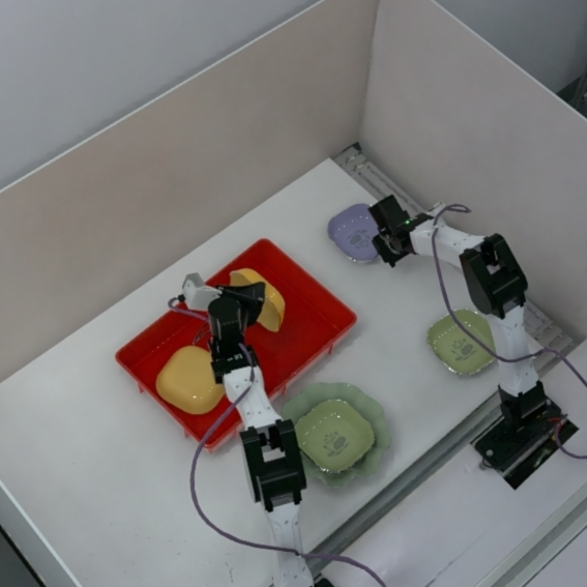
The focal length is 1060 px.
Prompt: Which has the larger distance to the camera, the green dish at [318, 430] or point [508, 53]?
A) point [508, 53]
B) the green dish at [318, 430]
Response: A)

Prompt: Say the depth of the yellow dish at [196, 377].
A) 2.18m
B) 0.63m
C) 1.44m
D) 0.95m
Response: A)

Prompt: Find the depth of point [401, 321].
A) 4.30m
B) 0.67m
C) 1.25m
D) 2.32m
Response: D)

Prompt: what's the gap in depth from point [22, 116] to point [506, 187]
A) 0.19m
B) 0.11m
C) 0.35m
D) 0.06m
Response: C)

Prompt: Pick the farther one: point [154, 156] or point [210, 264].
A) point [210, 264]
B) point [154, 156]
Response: A)

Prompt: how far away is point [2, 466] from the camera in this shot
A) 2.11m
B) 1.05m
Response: A)

